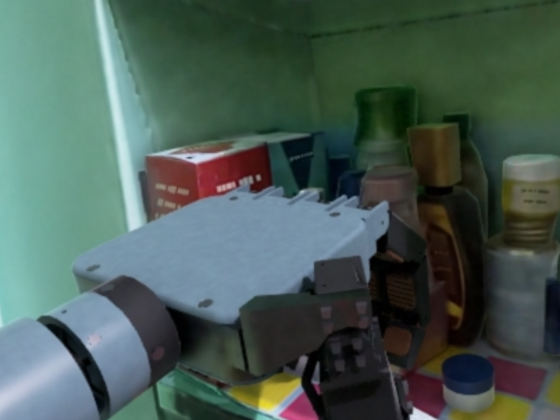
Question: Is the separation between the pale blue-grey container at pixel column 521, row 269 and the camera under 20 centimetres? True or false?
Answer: false

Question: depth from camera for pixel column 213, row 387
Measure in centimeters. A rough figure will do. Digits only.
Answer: 38

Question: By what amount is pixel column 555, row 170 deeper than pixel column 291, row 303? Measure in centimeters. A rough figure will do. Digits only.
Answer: 15

